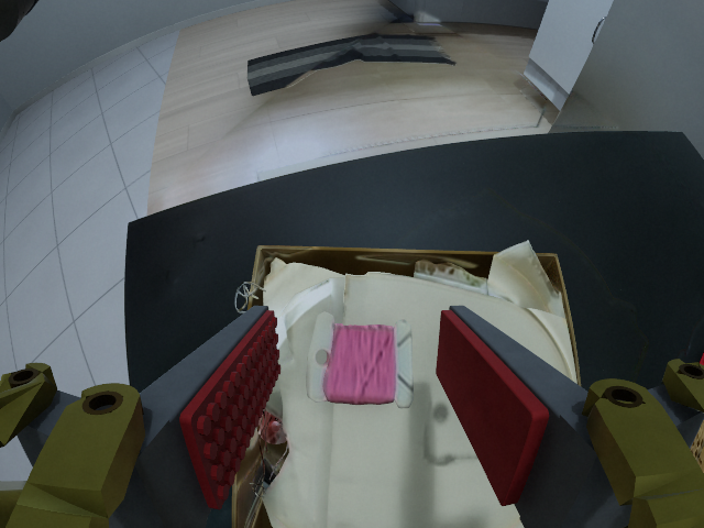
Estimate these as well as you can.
Depth reading at the pink floss card at (380,365) (cm)?
12.2 centimeters.
When you look at this photo, can you tell me which of the two, the spot at (372,286) or the spot at (336,176), is positioned farther away from the camera that took it?
Probably the spot at (336,176).
Ranking the spot at (341,413) and the spot at (134,341) by distance from the camera, which comes out farther?
The spot at (134,341) is more distant.
What's the range from the camera to the spot at (458,223) (cm)?
I'd estimate 22.1 centimeters.
How far is the spot at (230,341) from me, looking through this camera (cm)?
Its depth is about 6.6 centimeters.
what is distance of the spot at (411,359) to the camera
Report lengths in cm.
I'd estimate 12.5 centimeters.
Based on this photo, what's the distance between the pink floss card at (380,365) and the spot at (372,286) (cm)?
Somewhere around 3.4 centimeters.
